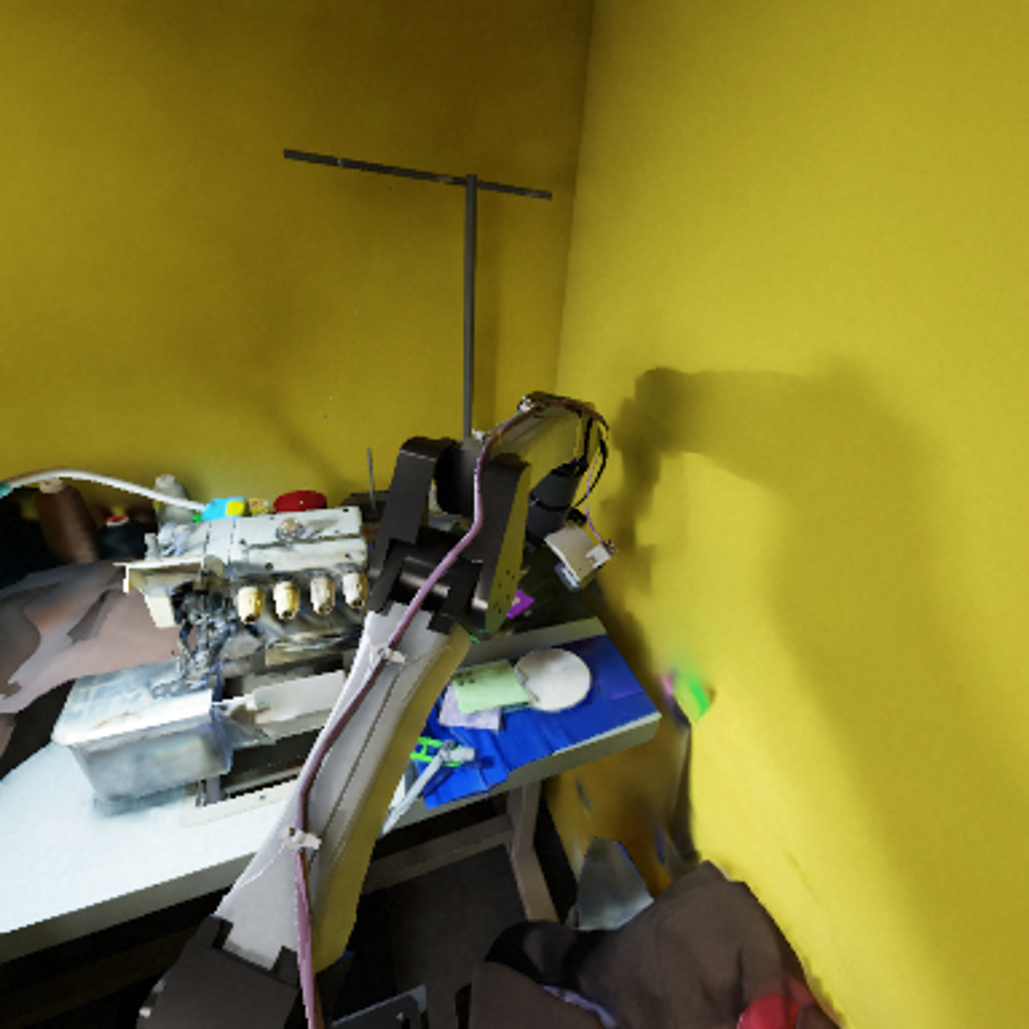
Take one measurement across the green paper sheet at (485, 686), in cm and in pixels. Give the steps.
Physical size: about 7.3 cm
Edge pixels: (455, 693), (516, 680)
Apparent size = sqrt((516 - 455)^2 + (693 - 680)^2) = 62 px
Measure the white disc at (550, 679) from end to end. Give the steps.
Physical size: about 9.1 cm
Edge pixels: (517, 679), (589, 679)
Apparent size = 589 - 517 = 72 px
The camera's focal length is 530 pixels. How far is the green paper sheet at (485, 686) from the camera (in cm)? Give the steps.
Depth = focal length * physical size / apparent size = 530 * 7.3 / 62 = 62.4 cm
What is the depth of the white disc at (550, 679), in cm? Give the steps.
Depth = focal length * physical size / apparent size = 530 * 9.1 / 72 = 67.0 cm
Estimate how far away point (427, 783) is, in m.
0.531
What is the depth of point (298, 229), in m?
0.683
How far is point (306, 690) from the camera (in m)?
0.498
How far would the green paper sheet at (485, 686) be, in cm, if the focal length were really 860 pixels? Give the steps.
Depth = focal length * physical size / apparent size = 860 * 7.3 / 62 = 101.3 cm
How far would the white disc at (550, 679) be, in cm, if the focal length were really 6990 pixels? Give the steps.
Depth = focal length * physical size / apparent size = 6990 * 9.1 / 72 = 883.5 cm
